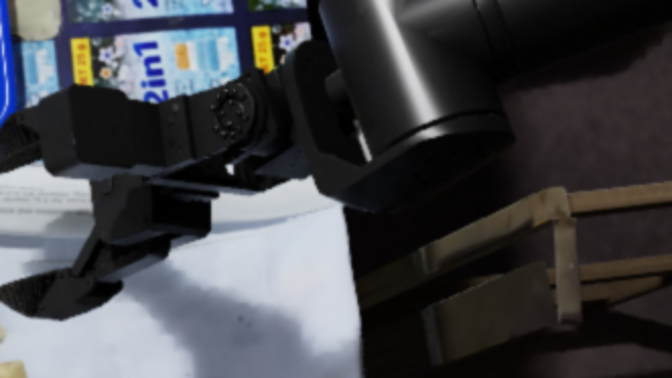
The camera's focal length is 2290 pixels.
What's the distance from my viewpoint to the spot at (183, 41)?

That's 1.61 m.

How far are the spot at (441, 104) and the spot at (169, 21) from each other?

About 0.44 m.

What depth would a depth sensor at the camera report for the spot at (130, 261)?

The camera is 1.37 m from the spot at (130, 261).

